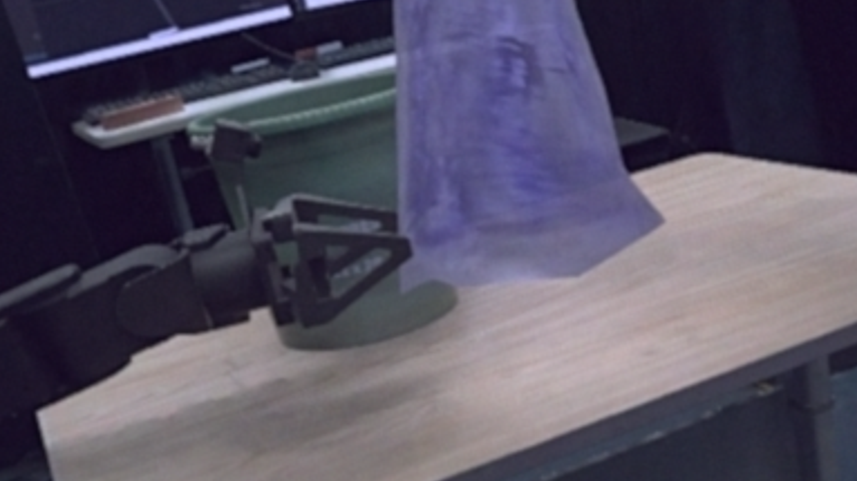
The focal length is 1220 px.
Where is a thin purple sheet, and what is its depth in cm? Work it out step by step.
Position in the image: (475, 101)
Edge pixels: (396, 132), (612, 124)
Size in pixels = sqrt((612 - 396)^2 + (132 - 124)^2) = 216 px
Actual size ≈ 15.0 cm
Distance from the camera = focal length * actual size / size in pixels = 1220 * 15.0 / 216 = 84.7 cm
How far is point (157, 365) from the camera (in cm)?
108.5
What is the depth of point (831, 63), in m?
2.563
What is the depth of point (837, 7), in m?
2.518
